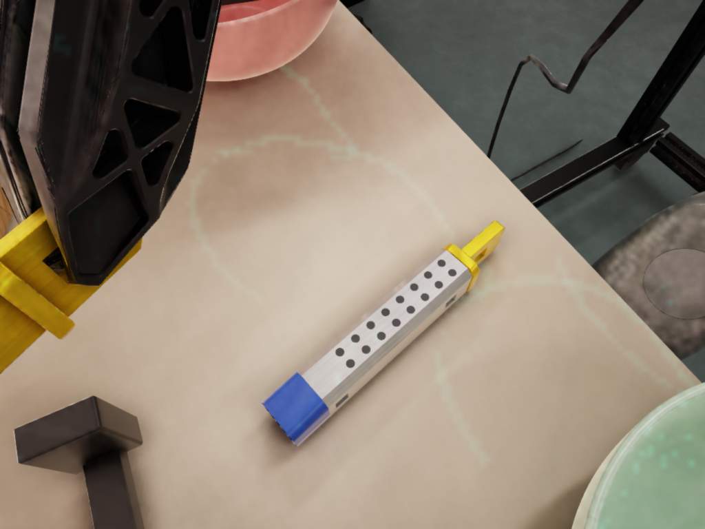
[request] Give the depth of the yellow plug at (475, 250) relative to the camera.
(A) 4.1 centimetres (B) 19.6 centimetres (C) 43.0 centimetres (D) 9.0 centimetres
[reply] B
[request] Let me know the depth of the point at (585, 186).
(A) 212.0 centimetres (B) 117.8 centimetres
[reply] B
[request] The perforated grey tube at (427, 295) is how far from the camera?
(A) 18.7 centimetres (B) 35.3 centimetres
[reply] A
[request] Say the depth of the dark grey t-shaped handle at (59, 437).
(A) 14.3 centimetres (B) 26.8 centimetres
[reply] A
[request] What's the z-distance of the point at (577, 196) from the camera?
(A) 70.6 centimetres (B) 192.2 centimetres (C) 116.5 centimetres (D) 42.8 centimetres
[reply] C
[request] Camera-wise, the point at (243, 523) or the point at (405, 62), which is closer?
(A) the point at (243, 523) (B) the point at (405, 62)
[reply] A
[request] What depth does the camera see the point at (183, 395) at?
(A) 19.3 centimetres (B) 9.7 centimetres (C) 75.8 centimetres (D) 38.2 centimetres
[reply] A
